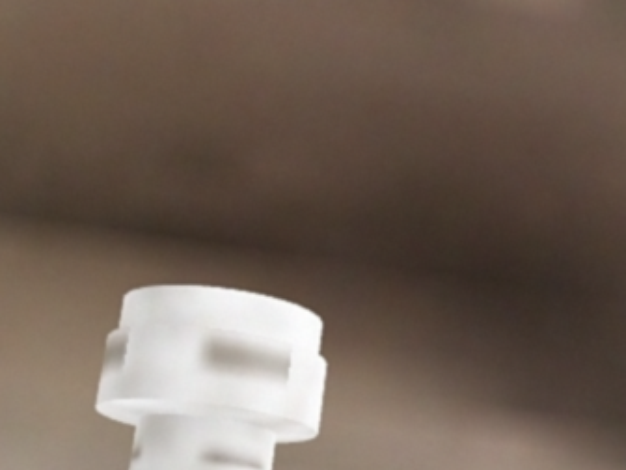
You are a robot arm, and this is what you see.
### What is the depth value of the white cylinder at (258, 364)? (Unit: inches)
approx. 5 in

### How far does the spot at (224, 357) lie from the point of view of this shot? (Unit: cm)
approx. 12 cm

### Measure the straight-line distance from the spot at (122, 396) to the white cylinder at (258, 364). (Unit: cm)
approx. 1 cm

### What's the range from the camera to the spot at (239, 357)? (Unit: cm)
approx. 12 cm

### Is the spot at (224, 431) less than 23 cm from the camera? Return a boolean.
true

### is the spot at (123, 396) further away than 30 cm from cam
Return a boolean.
false

